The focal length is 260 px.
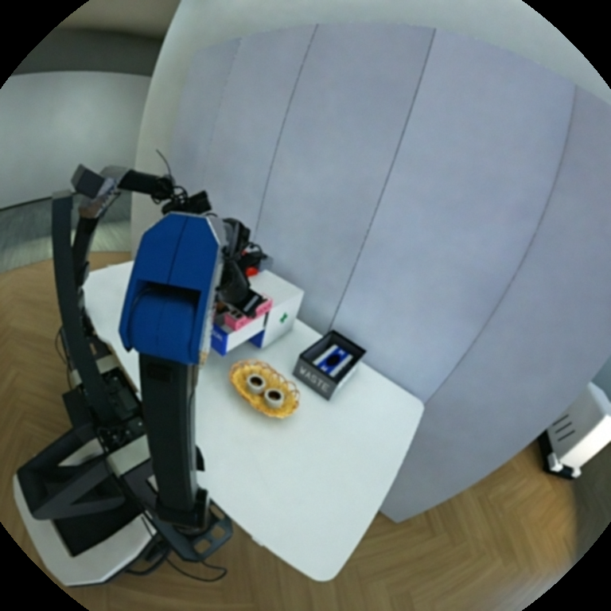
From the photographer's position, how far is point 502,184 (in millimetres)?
438

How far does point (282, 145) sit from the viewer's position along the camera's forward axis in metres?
0.737

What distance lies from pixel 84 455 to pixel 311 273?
1.124 meters

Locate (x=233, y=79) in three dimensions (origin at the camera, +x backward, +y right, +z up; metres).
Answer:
(-0.747, -0.297, 0.930)

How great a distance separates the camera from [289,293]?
749mm

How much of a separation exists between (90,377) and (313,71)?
1.015 m

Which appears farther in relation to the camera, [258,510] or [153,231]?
[258,510]

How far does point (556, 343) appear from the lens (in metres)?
0.432

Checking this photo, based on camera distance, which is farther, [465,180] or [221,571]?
[221,571]

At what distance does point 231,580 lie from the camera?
1.881 ft

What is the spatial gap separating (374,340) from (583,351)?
0.638 metres

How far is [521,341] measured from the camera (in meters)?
0.502

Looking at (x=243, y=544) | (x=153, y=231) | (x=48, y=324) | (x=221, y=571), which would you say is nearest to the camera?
(x=153, y=231)

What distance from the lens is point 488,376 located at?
57.9cm

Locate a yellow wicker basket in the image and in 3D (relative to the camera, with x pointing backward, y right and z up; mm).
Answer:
(290, 400), at (-572, -34, -221)

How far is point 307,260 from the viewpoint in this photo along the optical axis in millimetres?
820

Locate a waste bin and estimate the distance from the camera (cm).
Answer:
(309, 375), 64.8 cm

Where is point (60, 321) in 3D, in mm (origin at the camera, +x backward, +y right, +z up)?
(-1311, -1843, -122)

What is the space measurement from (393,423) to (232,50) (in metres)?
1.531
